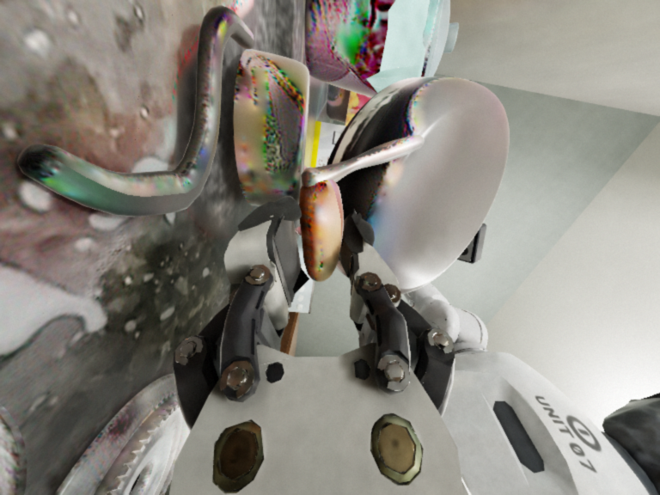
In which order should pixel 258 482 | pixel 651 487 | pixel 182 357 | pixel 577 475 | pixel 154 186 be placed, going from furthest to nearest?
pixel 651 487 > pixel 577 475 > pixel 154 186 > pixel 182 357 > pixel 258 482

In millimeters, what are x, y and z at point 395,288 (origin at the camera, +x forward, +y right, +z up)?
(92, 28, -17)

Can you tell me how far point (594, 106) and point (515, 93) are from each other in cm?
44.0

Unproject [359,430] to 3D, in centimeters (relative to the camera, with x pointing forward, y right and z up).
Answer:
(5.6, 0.8, -4.7)

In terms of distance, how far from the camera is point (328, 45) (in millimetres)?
285

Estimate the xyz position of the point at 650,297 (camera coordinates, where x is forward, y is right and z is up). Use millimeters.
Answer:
(1123, 1658, -260)

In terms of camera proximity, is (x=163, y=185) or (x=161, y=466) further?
(x=161, y=466)

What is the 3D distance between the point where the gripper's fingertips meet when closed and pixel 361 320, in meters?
0.060

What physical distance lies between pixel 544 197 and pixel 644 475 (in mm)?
1660

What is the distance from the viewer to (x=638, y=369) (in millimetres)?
1119

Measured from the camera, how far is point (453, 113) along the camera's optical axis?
12.1cm

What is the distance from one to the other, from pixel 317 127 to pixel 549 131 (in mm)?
1527

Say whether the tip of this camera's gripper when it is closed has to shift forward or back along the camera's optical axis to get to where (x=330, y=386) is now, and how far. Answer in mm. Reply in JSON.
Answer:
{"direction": "back", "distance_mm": 69}

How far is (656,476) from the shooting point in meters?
0.295

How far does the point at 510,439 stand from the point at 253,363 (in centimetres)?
37.9

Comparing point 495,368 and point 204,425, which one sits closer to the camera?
point 204,425

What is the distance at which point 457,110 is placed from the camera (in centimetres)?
12.1

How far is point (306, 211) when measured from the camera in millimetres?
100

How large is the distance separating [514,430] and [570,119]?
1741 mm

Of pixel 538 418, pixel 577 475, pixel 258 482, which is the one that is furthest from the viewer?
pixel 538 418

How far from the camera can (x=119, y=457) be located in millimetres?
107

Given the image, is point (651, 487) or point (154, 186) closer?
point (154, 186)

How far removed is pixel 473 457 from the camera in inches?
10.24

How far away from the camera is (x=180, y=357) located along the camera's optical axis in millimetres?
72

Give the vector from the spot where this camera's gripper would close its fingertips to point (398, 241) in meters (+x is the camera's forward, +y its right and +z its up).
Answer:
(0.018, 0.053, -0.010)

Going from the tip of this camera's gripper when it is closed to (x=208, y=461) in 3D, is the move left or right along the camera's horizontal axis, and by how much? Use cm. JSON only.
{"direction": "left", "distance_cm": 2.4}

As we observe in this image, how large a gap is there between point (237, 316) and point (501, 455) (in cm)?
37.3
